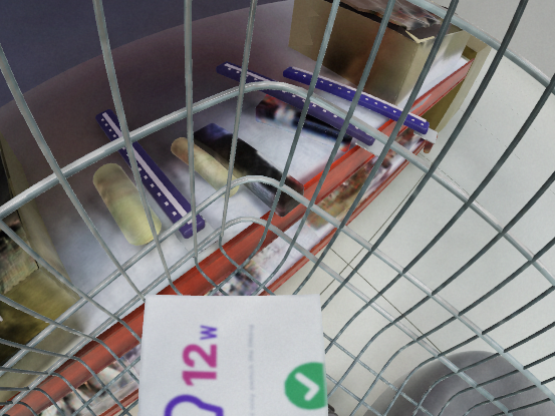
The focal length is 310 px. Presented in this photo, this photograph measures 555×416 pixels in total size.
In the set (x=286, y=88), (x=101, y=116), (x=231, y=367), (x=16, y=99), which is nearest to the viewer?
(x=16, y=99)

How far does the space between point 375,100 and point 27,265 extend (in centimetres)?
50.3

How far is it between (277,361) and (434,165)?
0.10 m

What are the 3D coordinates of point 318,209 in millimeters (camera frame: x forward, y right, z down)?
(182, 24, 1)

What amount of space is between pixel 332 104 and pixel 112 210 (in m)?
0.24

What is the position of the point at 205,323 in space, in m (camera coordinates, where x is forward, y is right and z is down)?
(0.102, -0.025, 0.041)

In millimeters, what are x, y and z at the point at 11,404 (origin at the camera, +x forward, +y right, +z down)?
(133, -191, 146)

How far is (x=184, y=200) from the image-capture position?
31.6 cm

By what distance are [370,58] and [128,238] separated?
0.26m

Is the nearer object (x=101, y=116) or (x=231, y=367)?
(x=231, y=367)

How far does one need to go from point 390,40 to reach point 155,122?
0.46 m

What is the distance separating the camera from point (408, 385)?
47.5 centimetres

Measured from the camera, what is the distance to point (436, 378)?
17.11 inches

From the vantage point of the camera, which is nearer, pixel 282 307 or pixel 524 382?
pixel 282 307

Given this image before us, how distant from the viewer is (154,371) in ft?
0.29

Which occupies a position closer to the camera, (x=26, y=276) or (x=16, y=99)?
(x=16, y=99)

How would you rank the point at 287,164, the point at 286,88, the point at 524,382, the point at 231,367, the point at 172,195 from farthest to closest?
the point at 524,382
the point at 172,195
the point at 287,164
the point at 286,88
the point at 231,367

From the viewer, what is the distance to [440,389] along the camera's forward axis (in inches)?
16.06

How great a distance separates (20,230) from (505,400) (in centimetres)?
75.1

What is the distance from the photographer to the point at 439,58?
54.0 cm

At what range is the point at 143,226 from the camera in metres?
0.27

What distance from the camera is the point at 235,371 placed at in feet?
0.31

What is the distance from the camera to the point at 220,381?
0.09 meters
